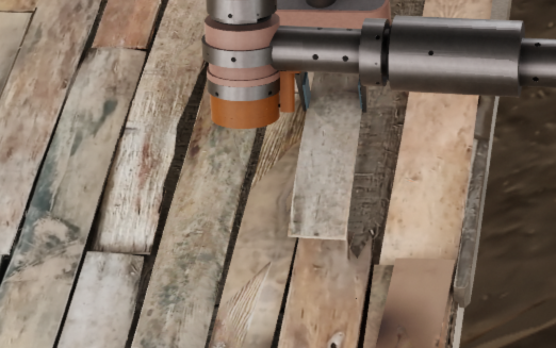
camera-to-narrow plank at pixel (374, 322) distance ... 6.5 ft
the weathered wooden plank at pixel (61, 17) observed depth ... 7.8 ft
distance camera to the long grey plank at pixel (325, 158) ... 6.9 ft
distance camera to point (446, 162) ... 7.0 ft
